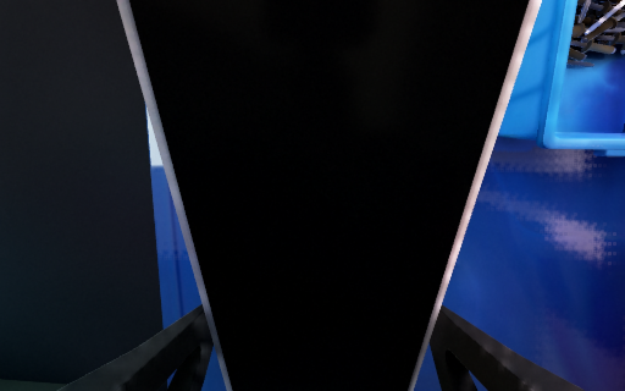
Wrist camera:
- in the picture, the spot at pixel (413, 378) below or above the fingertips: Below
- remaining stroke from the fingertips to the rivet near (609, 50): 10.8 cm
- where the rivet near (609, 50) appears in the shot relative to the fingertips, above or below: Above
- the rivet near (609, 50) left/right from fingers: Right by 16.8 cm
